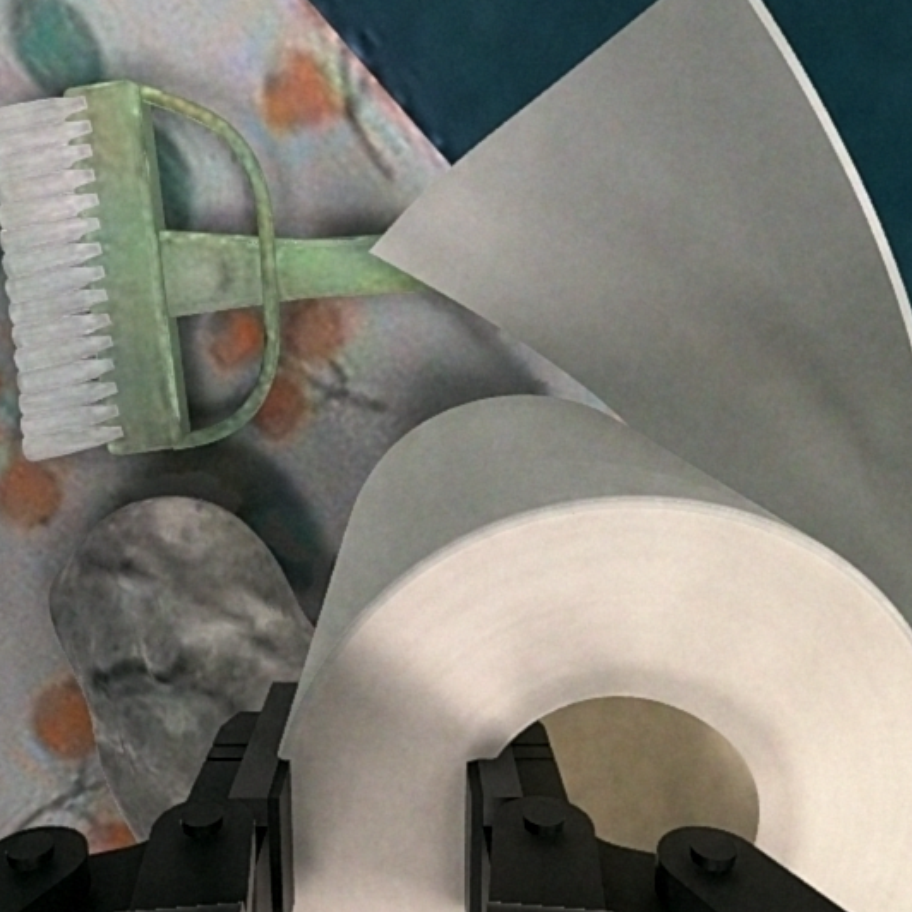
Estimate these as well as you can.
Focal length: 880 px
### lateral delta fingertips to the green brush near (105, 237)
Compared with the fingertips, the green brush sits off to the side by 82 millimeters left.

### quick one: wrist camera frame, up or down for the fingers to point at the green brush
Judging by the wrist camera, the tool tip reaches alignment with the green brush by moving up.

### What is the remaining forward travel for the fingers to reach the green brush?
Along the gripper's pointing direction, the green brush lies ahead of the fingertips by 128 millimeters.

